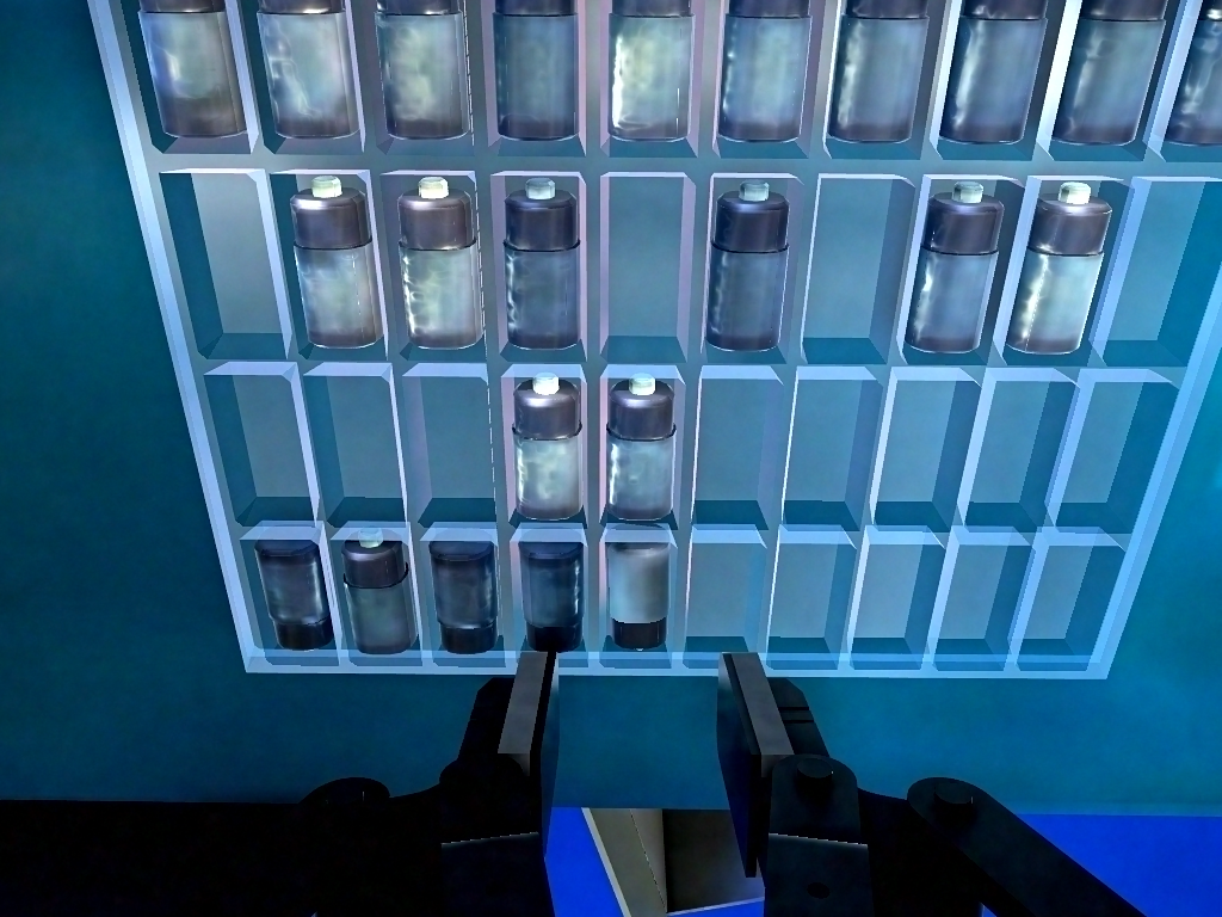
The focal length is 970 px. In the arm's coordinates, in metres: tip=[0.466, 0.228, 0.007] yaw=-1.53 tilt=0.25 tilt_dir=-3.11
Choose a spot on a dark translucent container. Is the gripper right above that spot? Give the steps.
Dark translucent container: pixel (452, 578)
Where the gripper would land: (636, 633)
Offset right in the picture: about -0.035 m
Offset up in the picture: about 0.021 m
Picture right, in the arm's axes = (cos(yaw), sin(yaw)) = (cos(-1.53), sin(-1.53)) = (0.041, -0.999)
Picture up, in the arm's axes = (-sin(yaw), cos(yaw)) = (0.999, 0.041)
Move = offset right * picture right + offset up * picture up = -0.035 * (0.041, -0.999) + 0.021 * (0.999, 0.041) = (0.020, 0.036) m
New position = tip + move = (0.466, 0.228) + (0.020, 0.036) = (0.486, 0.264) m
Length of the move = sqrt(0.020^2 + 0.036^2) = 0.041 m
Lined up (within 0.02 m)? 0.041 >= 0.02, so no
